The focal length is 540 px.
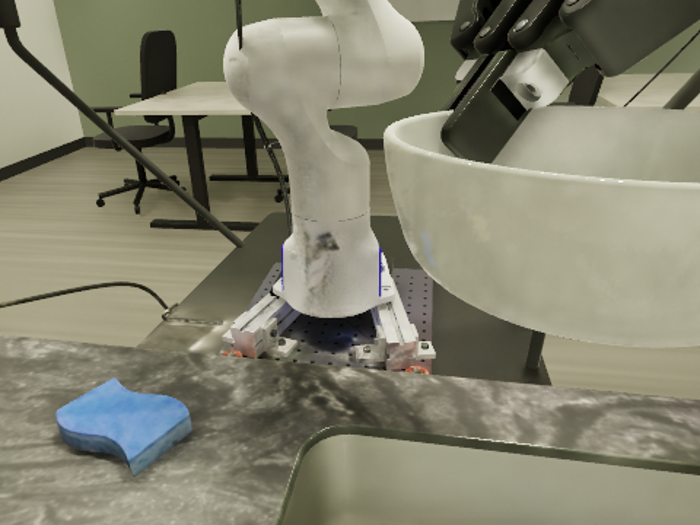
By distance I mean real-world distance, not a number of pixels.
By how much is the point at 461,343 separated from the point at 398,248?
0.36 m

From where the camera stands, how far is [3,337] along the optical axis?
0.63 meters

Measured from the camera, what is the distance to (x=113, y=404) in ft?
1.61

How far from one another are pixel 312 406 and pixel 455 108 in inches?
15.32

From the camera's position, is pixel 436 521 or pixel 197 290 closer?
pixel 436 521

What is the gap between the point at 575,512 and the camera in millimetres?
495

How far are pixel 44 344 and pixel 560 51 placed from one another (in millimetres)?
636

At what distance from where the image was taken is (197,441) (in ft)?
1.57

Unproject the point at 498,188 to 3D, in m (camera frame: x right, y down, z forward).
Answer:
(0.029, -0.015, 0.110)

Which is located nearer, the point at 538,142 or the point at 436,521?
the point at 538,142

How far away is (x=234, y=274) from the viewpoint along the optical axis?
3.418 feet

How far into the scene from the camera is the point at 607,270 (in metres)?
0.11

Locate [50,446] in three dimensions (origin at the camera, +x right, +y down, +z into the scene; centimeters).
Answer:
(-26.9, 16.5, 47.2)

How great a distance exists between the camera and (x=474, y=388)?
21.37 inches

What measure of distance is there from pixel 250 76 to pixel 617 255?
1.886ft

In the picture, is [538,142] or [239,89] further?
[239,89]

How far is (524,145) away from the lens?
0.20 meters

